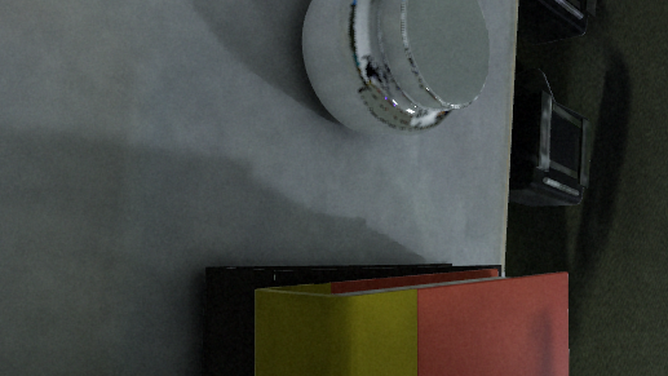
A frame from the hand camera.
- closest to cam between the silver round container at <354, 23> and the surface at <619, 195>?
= silver round container at <354, 23>
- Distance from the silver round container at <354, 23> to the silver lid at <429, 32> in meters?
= 0.031
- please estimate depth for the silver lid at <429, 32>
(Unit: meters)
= 0.256
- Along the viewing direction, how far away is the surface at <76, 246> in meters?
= 0.222
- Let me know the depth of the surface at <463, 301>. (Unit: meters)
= 0.211
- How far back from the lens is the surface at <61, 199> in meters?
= 0.220
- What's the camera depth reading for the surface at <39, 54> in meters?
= 0.219
